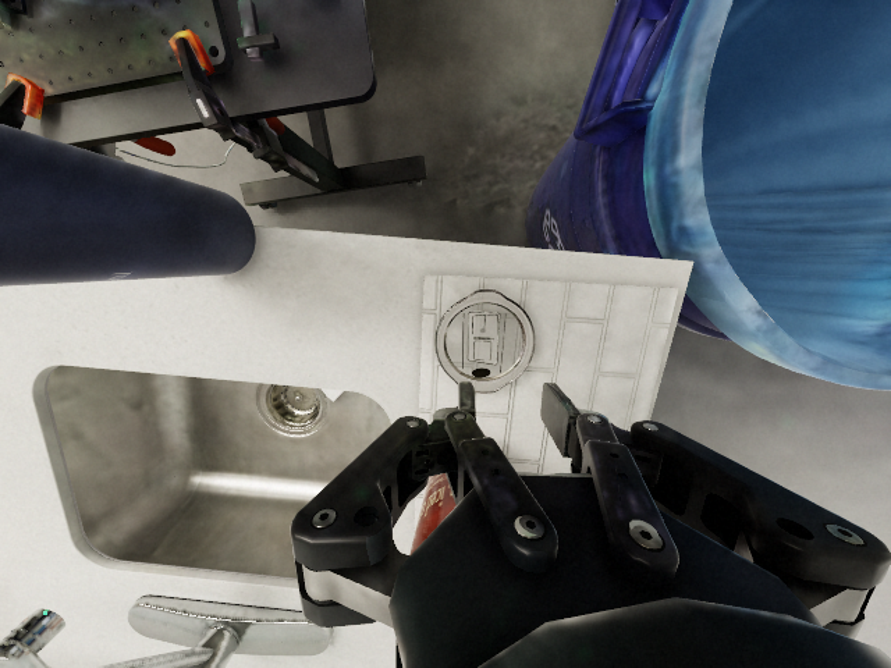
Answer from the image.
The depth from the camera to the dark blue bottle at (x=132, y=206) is 163 millimeters.
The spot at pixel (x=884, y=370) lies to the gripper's right.
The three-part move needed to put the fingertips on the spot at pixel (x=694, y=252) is 200 millimeters right, 82 millimeters up and 146 millimeters forward.
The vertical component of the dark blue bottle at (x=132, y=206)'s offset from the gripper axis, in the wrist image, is 103 millimeters up.
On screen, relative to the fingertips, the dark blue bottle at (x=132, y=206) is higher.
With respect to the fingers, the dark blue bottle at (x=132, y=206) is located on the left.
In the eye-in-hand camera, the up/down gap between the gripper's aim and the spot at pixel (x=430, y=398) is 55 millimeters down.
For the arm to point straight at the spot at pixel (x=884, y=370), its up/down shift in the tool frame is 36 millimeters down.
